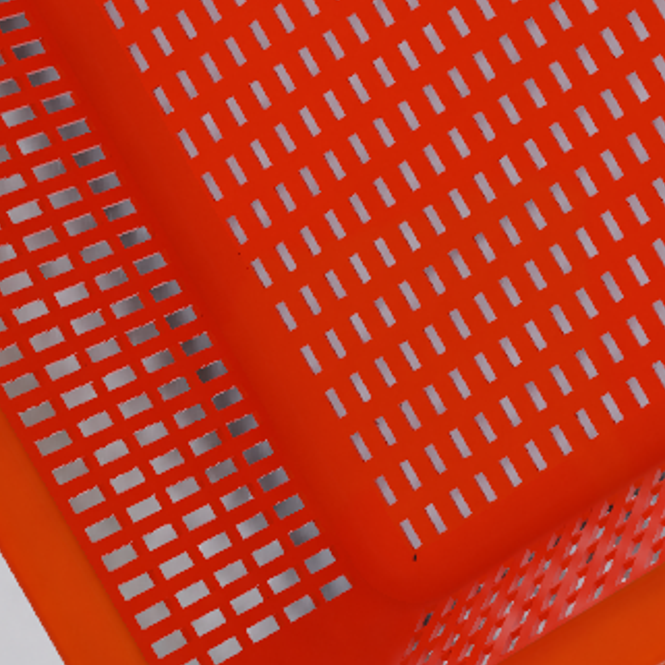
The scene depth at the spot at <477, 131> is 1.01 m.
The distance from the camera to the spot at <320, 30> is 1.02 m.
The spot at <479, 208> appears at a camera distance of 1.01 m.
The camera is separated from the spot at <452, 407> by 1.02 m.
The spot at <181, 83> sits 1.03 m from the camera.
The range from the camera to the spot at <566, 249> is 1.01 m.
distance from the spot at <566, 249> to the spot at <479, 208> is roughly 0.02 m
Looking through the camera, the spot at <297, 48> is about 1.02 m away.
